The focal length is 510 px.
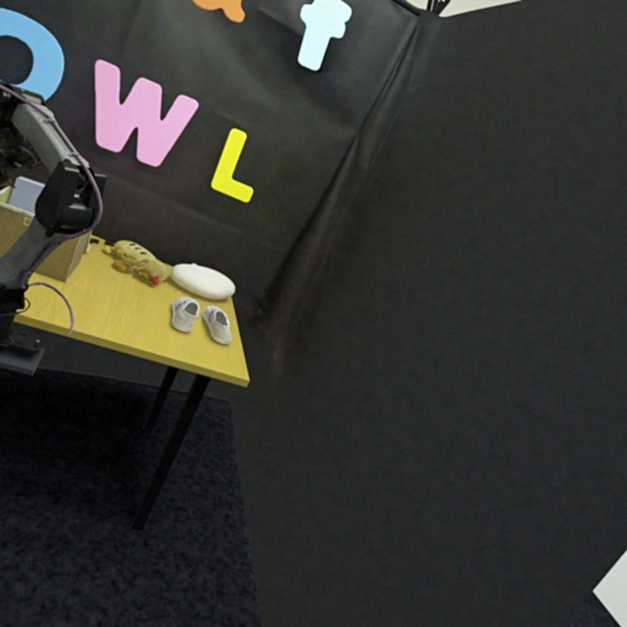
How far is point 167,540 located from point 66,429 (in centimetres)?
64.5

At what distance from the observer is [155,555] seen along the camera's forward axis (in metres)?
1.728

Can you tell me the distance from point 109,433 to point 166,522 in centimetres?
50.8

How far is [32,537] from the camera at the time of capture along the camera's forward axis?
62.61 inches

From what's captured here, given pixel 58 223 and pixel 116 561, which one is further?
pixel 116 561

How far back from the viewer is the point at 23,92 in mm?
1001

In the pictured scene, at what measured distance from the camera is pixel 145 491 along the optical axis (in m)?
1.761

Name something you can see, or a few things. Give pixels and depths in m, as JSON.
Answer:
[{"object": "white shoe", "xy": [216, 323], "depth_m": 1.623}, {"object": "yellow-brown animal toy", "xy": [156, 271], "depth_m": 1.794}]

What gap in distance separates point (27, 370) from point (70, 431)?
1091 millimetres

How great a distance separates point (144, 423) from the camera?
2.290 meters

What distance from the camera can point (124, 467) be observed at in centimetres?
203.1

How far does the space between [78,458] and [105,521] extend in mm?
315

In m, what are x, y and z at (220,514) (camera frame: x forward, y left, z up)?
(2.034, 0.371, -0.797)

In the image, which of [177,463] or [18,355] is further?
[177,463]

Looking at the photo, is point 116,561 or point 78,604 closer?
point 78,604

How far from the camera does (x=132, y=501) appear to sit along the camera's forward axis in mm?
1891

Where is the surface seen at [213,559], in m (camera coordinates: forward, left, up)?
(1.822, 0.355, -0.876)

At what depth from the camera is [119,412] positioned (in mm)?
2319
